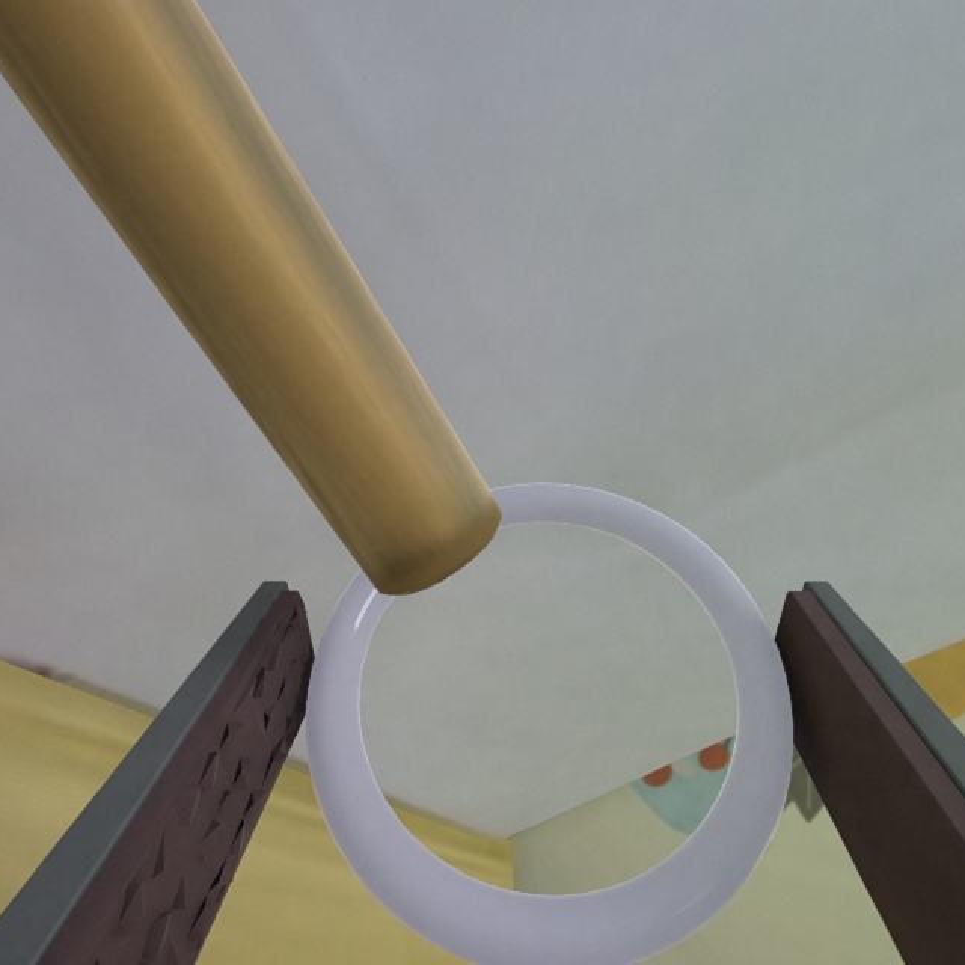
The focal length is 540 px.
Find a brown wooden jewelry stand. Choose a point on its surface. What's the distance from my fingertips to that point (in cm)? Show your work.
Where the fingertips would meet: pixel (545, 638), depth ≈ 8.5 cm
Brown wooden jewelry stand: pixel (336, 383), depth ≈ 5.1 cm
Forward = object depth − fingertip depth = 5.1 − 8.5 = -3.4 cm
Right of the fingertips ≈ -2.1 cm
Down from the fingertips ≈ -3.4 cm
Distance = √(forward² + right² + down²) = √((-3.4)² + (-2.1)² + (-3.4)²) = 5.2 cm
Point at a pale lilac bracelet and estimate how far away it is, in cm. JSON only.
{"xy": [644, 925], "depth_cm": 6.0}
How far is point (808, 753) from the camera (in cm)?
7.4
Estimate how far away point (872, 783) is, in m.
0.06
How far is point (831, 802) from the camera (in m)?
0.07
